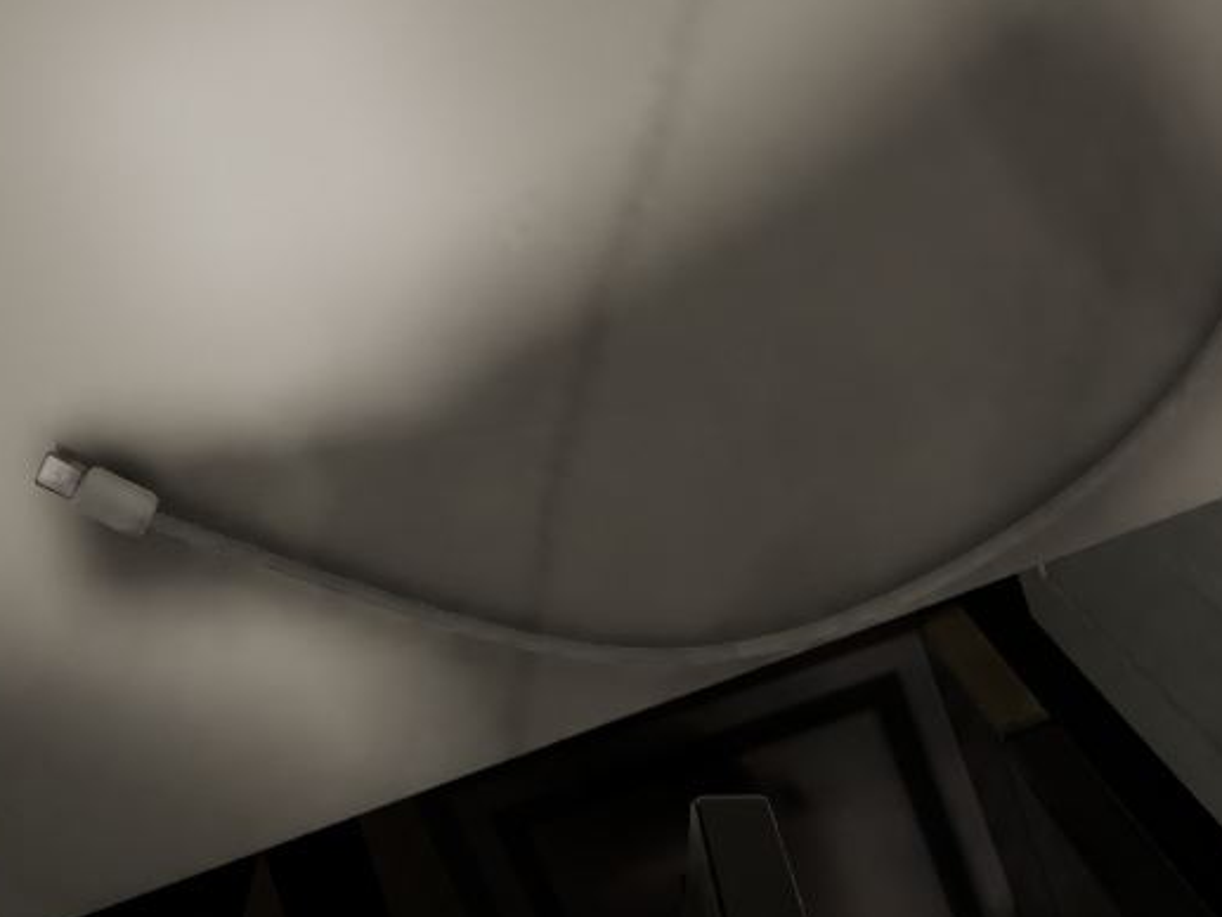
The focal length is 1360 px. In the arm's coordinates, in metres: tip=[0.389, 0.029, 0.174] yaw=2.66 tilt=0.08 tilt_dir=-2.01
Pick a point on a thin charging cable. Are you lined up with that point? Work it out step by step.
Thin charging cable: pixel (138, 509)
Where the gripper would land: (382, 526)
Offset right in the image ≈ -0.040 m
Offset up in the image ≈ 0.005 m
Image right, in the arm's axes = (cos(yaw), sin(yaw)) = (cos(2.66), sin(2.66)) = (-0.886, 0.463)
Image up, in the arm's axes = (-sin(yaw), cos(yaw)) = (-0.463, -0.886)
Move = offset right × image right + offset up × image up = -0.040 × (-0.886, 0.463) + 0.005 × (-0.463, -0.886) = (0.033, -0.023) m
Goal = tip + move = (0.389, 0.029) + (0.033, -0.023) = (0.422, 0.006) m
Length of the move = √(0.033² + (-0.023)²) = 0.040 m
Lined up (within 0.02 m)? 0.040 ≥ 0.02, so no
